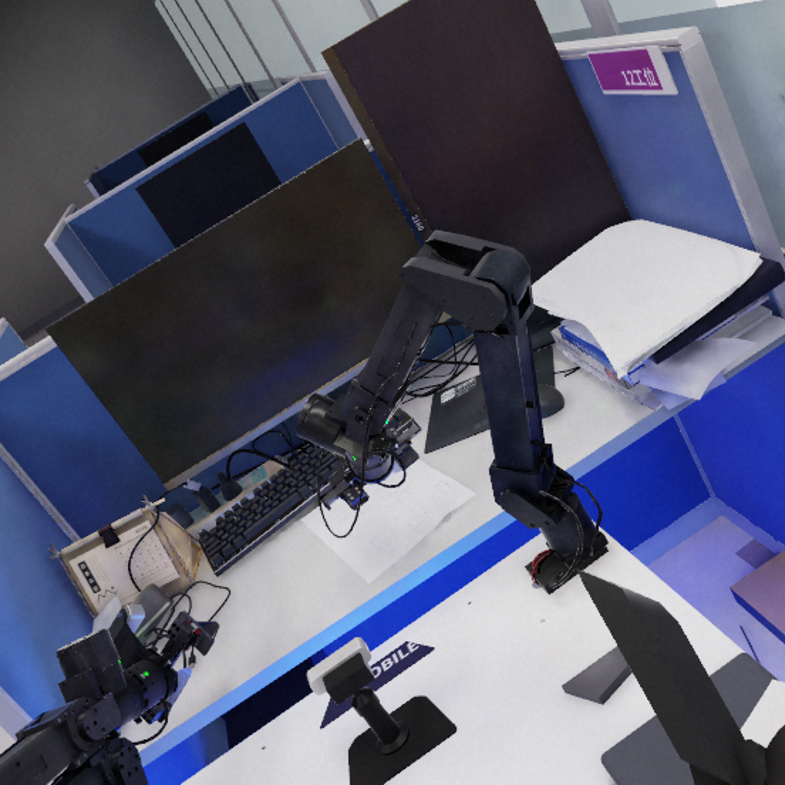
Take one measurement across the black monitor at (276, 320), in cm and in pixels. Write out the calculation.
Real span ~ 61.6 cm
Endpoints: (114, 419), (416, 236)
Apparent span = sqrt((416 - 114)**2 + (419 - 236)**2) = 353 px
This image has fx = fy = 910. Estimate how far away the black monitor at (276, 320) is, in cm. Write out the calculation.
Depth = focal length * real span / apparent span = 910 * 61.6 / 353 = 158.8 cm
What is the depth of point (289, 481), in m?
1.645
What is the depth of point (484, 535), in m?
1.312
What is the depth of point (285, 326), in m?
1.601
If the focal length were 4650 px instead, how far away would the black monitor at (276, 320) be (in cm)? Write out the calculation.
Depth = focal length * real span / apparent span = 4650 * 61.6 / 353 = 811.4 cm
